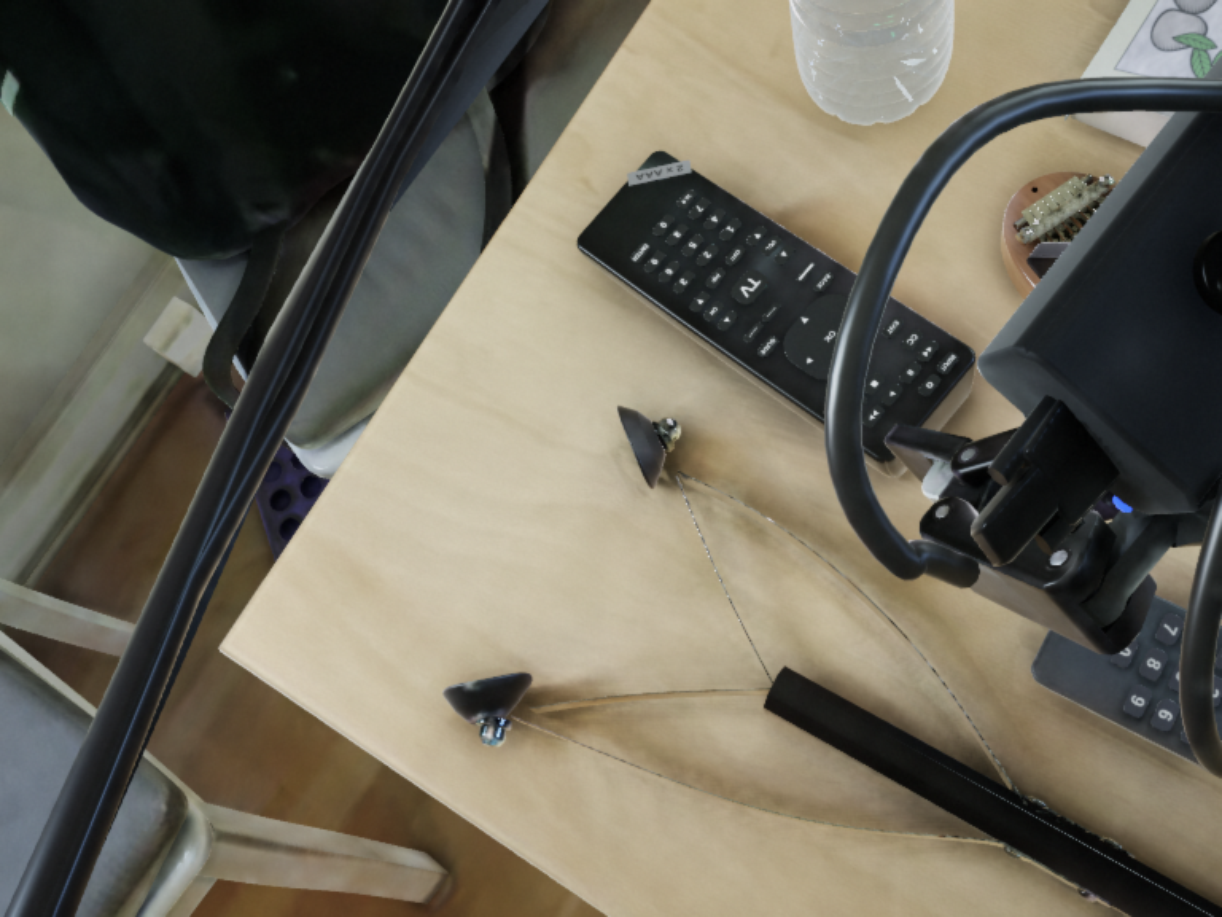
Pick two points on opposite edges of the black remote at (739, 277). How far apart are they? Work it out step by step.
Actual span ≈ 5.6 cm
Opposite edges: (695, 341), (778, 224)
Apparent span = sqrt((778 - 695)^2 + (341 - 224)^2) = 143 px
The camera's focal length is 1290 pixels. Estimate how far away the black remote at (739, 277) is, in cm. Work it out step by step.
Distance = focal length * actual span / apparent span = 1290 * 5.6 / 143 = 50.5 cm
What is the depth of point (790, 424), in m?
0.503
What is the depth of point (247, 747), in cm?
129.8
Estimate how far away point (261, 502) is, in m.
1.373
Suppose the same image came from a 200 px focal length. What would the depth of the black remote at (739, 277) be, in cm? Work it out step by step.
Distance = focal length * actual span / apparent span = 200 * 5.6 / 143 = 7.8 cm
